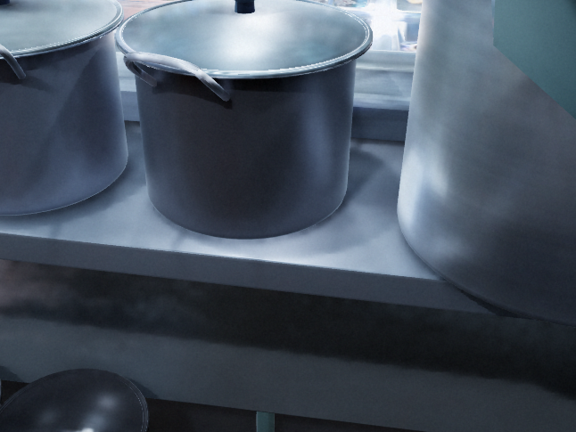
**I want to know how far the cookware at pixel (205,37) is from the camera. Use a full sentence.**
In camera coordinates, the cookware at pixel (205,37) has a depth of 0.665 m.

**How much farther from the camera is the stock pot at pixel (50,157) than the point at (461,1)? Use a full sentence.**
Compared with the point at (461,1), the stock pot at pixel (50,157) is farther from the lens by 0.185 m.

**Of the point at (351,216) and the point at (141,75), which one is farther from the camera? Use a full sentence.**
As for the point at (141,75) and the point at (351,216), the farther away is the point at (351,216).

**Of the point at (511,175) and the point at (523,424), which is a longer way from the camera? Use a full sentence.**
Ranking the point at (511,175) and the point at (523,424) by depth, the farther comes out as the point at (523,424).

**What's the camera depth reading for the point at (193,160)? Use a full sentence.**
The point at (193,160) has a depth from the camera of 0.690 m.

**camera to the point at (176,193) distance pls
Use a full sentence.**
Seen from the camera, the point at (176,193) lies at a depth of 0.726 m.

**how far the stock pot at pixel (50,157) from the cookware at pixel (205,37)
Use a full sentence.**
The direct distance between the stock pot at pixel (50,157) and the cookware at pixel (205,37) works out to 0.233 m.

